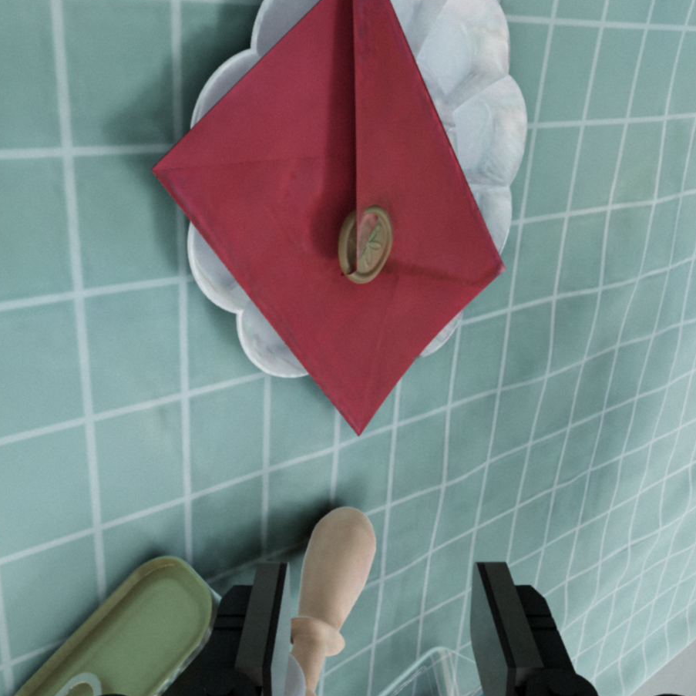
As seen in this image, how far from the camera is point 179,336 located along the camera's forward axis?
0.306 meters

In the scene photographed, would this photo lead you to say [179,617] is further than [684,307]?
No

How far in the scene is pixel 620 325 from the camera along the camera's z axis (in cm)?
51.4

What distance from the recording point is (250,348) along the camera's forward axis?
31.7 cm

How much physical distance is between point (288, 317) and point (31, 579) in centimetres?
13.9

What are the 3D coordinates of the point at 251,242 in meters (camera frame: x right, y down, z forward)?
(-0.035, -0.038, 0.290)

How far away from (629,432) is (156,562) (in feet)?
1.232

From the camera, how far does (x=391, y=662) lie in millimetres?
481

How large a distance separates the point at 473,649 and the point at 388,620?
297mm

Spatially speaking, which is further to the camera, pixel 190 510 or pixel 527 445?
pixel 527 445

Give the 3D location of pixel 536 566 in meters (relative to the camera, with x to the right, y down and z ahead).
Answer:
(0.133, 0.154, 0.560)

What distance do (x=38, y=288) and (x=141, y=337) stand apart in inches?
1.71

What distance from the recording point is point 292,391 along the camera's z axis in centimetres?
35.1

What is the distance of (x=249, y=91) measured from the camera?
27.0cm

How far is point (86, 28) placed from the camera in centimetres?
24.7

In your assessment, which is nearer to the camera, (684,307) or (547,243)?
(547,243)

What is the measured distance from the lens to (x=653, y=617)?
74.1 cm

